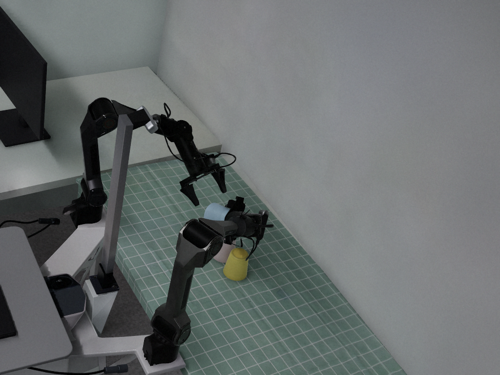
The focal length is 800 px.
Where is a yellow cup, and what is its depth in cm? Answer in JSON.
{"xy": [238, 264], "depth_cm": 245.2}
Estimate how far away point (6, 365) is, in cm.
196.4
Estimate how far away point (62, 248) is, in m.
2.467
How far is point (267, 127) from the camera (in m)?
2.764
